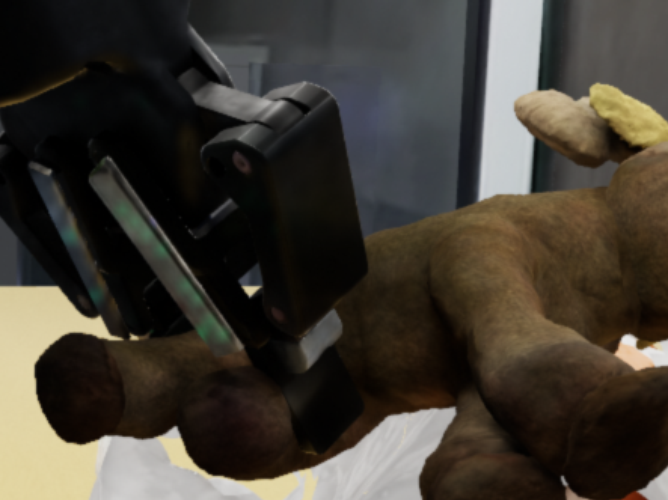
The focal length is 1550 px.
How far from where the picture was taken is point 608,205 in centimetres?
45.2

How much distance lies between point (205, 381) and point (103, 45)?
9.7 cm

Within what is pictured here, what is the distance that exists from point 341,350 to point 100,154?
0.335 ft

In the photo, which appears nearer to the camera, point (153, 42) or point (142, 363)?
point (153, 42)

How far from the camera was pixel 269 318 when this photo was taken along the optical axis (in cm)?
38.6

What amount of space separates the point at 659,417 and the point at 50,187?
165mm

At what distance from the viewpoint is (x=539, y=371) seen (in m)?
0.36

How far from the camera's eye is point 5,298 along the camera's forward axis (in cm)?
181.2

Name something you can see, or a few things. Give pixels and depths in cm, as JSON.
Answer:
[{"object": "brown plush moose", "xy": [466, 291], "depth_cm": 39.9}]

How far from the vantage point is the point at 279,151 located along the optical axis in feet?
1.15

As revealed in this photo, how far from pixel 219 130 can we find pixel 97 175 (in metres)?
0.04

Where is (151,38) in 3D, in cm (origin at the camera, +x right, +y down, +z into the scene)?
(-4.3, -5.0, 36.3)

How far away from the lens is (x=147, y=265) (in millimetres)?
429

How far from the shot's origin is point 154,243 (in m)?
0.39

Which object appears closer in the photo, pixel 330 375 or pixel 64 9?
pixel 64 9

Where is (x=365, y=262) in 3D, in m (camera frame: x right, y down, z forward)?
(0.008, 0.003, 0.390)

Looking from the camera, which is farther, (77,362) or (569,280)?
(569,280)

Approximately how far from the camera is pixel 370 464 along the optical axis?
82.9 cm
